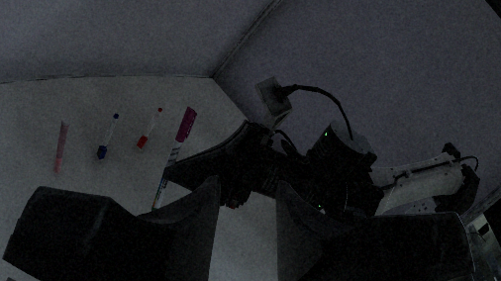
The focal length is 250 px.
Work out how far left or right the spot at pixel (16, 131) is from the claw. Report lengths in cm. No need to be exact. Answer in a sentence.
To be in line with the spot at pixel (16, 131), the fingertips should slide 41 cm left.
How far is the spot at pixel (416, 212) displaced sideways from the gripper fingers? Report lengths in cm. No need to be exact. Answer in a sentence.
The off-center distance of the spot at pixel (416, 212) from the gripper centerline is 33 cm right.
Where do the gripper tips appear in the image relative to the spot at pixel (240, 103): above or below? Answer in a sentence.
In the image, the gripper tips are below the spot at pixel (240, 103).
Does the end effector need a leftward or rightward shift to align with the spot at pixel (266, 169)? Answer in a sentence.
With respect to the fingers, the spot at pixel (266, 169) is located on the right.
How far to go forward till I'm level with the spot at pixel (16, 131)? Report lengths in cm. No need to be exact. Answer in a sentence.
The remaining forward travel before the fingers are even with the spot at pixel (16, 131) is 12 cm.
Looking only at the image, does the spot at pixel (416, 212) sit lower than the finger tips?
Yes.
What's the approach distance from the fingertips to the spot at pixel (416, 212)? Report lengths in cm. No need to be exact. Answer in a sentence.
Ignoring sideways offset, the spot at pixel (416, 212) is ahead of the fingertips along the tool axis by 12 cm.
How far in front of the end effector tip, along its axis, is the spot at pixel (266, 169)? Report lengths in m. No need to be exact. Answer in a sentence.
The axial distance from the jaws to the spot at pixel (266, 169) is 0.09 m.
